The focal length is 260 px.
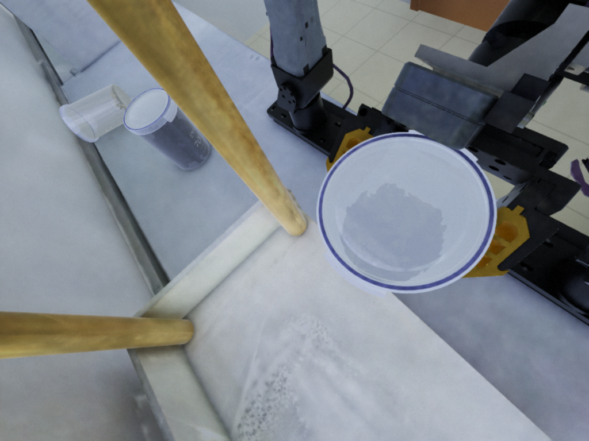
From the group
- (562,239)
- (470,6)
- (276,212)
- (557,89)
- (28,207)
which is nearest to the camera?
(276,212)

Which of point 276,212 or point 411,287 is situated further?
point 276,212

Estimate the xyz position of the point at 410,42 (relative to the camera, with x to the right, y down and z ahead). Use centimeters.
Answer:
(70.8, -108.2, 159.8)

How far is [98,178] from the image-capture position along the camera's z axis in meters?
0.626

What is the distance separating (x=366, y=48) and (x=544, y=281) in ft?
5.930

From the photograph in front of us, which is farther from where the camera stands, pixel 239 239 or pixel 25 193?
pixel 25 193

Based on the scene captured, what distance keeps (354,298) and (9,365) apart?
31.2cm

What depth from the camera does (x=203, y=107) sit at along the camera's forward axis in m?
0.142

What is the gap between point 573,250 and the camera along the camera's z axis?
12.61 inches

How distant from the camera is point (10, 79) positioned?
0.663 metres

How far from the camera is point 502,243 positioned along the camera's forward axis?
0.516 ft

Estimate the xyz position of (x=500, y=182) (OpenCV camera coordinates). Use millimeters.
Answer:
(905, -166, 1156)

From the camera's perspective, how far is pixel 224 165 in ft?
1.852

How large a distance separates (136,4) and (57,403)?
12.13 inches

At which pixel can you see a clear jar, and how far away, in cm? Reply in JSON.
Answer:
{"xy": [353, 278], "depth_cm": 15.6}

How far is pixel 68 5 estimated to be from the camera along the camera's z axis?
0.784m

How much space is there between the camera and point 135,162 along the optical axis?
648 mm

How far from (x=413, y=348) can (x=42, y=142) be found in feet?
2.514
